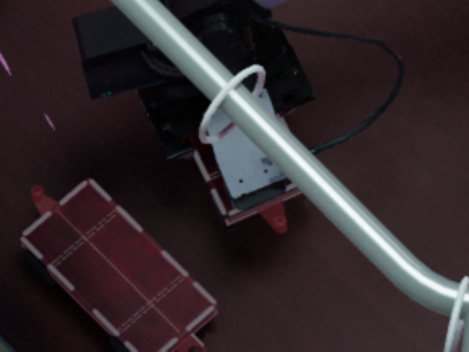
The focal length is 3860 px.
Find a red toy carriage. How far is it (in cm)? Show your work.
Pixel: (167, 294)
Edges: (82, 306), (150, 237)
Span in pixels = √((150 − 82)² + (306 − 237)²) = 97 px
True span ≈ 7.7 cm
Distance from the camera = focal length × true span ÷ span in pixels = 3860 × 7.7 ÷ 97 = 306.4 cm
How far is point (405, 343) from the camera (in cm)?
298.2
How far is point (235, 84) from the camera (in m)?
2.048
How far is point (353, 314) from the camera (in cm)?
299.5
